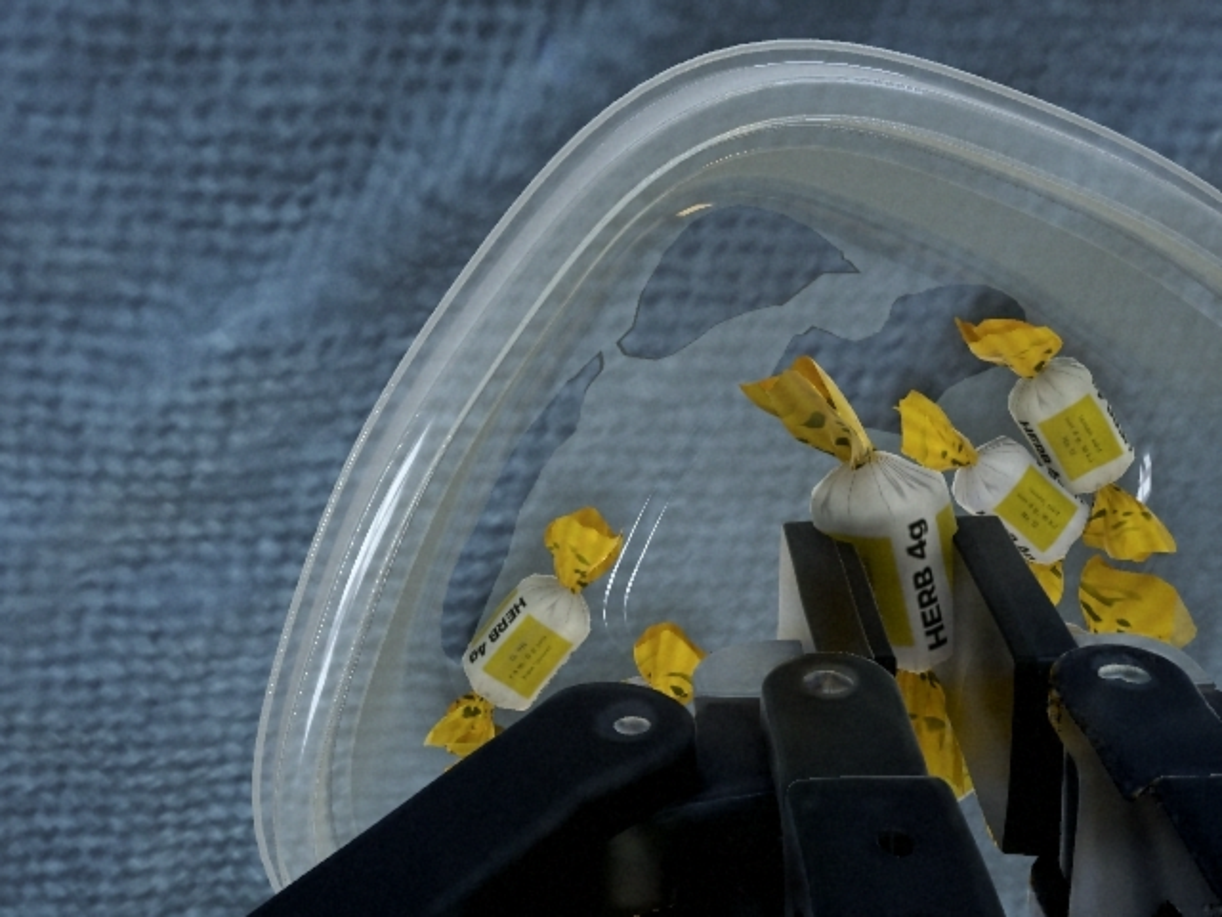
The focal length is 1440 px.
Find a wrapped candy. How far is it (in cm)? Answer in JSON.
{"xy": [1074, 407], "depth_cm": 25.5}
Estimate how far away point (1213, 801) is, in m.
0.099
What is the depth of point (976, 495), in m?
0.258
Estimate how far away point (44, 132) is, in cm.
22.8
